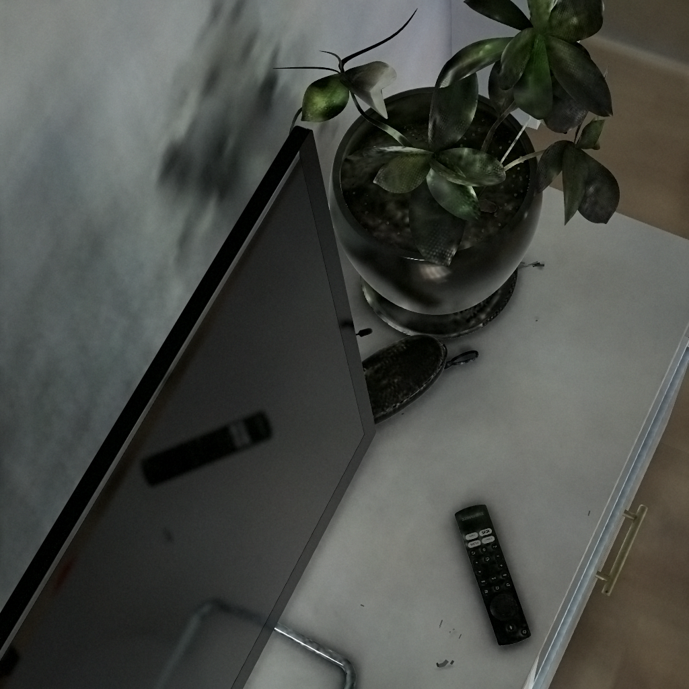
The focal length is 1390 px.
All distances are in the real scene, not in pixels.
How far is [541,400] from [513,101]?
0.393m

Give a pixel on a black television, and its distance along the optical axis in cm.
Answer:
[226, 442], 113.1 cm

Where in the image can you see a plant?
(414, 164)

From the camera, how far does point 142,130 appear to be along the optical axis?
4.333 ft

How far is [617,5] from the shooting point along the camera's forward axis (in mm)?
2588

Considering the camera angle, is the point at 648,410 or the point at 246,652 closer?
the point at 246,652

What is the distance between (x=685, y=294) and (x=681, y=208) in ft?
2.577

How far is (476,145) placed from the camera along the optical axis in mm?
1499

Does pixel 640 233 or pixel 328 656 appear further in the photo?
pixel 640 233

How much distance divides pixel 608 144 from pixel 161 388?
5.401 ft

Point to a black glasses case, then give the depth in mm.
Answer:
[408,373], 1574 mm

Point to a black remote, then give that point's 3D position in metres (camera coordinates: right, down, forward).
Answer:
[490, 556], at (0.159, 0.230, 1.511)

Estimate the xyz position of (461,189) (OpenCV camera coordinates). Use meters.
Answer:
(0.112, -0.149, 1.337)

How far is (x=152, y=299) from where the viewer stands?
1.493m

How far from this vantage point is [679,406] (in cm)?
223.5

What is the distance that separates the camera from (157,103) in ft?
4.363

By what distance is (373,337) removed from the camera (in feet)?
5.421

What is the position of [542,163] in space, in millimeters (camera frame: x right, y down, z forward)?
(193, -177, 1357)

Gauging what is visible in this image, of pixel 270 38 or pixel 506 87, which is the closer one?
pixel 506 87

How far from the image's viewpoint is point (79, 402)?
141.5 cm

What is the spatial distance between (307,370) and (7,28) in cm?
40.0
